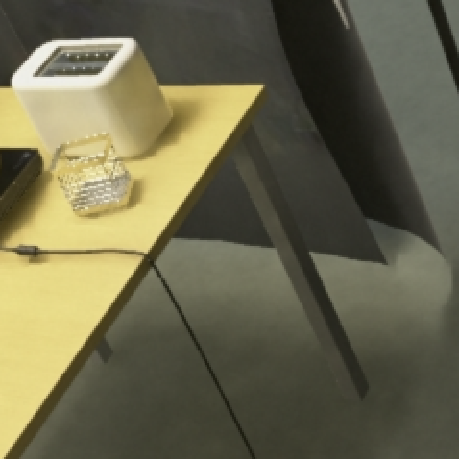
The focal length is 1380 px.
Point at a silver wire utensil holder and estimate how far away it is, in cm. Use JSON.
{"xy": [83, 198], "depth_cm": 225.9}
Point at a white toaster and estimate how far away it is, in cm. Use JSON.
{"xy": [127, 96], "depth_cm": 225.4}
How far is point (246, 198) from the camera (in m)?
3.115
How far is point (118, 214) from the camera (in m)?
2.201
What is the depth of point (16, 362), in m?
2.000
